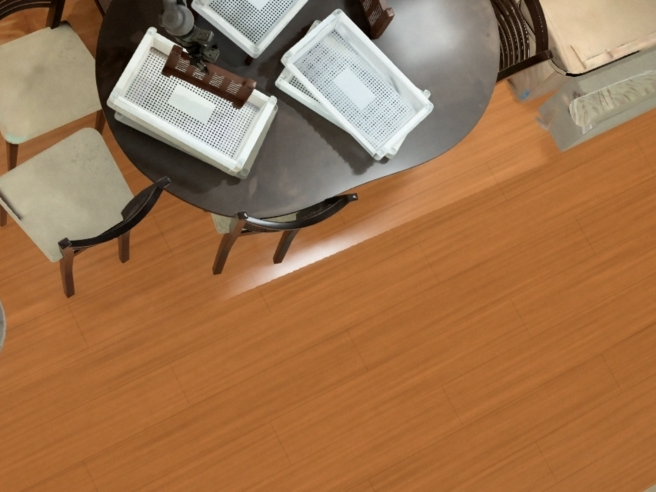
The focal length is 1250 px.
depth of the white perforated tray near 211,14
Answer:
4.48 m
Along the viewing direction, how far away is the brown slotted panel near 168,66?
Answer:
4.27 m
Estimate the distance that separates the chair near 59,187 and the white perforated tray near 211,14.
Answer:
0.84 m
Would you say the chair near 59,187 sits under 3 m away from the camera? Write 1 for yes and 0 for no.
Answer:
0
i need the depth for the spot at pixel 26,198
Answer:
4.56 m
